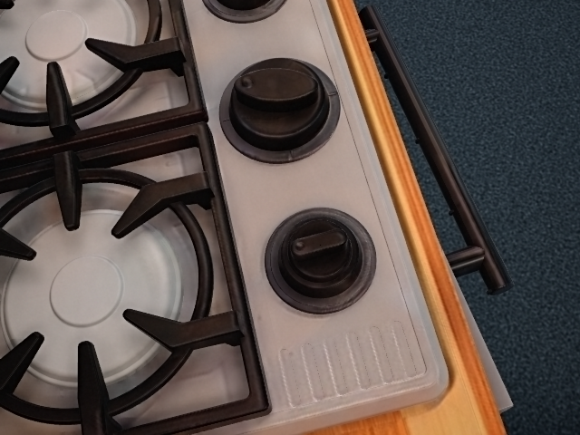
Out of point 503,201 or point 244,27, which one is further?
point 503,201

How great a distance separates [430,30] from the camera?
1.036 meters

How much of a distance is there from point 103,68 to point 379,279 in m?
0.179

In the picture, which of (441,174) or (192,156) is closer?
(192,156)

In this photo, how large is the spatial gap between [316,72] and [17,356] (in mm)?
194

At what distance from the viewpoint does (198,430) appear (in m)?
0.275

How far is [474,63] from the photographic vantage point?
100.7 cm

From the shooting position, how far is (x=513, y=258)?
34.83 inches

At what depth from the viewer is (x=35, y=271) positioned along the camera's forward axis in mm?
305

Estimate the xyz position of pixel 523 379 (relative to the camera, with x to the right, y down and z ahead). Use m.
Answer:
(0.288, 0.200, 0.824)

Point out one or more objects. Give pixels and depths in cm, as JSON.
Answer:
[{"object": "oven door", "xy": [465, 261], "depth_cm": 37.2}, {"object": "knob", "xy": [293, 101], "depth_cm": 31.3}]

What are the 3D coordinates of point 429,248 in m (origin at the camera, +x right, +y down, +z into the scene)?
(0.066, 0.015, 0.316)

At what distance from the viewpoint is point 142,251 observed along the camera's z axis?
1.002 ft

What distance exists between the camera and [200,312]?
0.284m

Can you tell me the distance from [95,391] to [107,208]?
92 mm

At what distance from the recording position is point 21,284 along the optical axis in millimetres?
303

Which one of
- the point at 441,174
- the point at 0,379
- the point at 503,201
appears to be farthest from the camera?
the point at 503,201

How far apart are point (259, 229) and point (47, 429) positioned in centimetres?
12.6
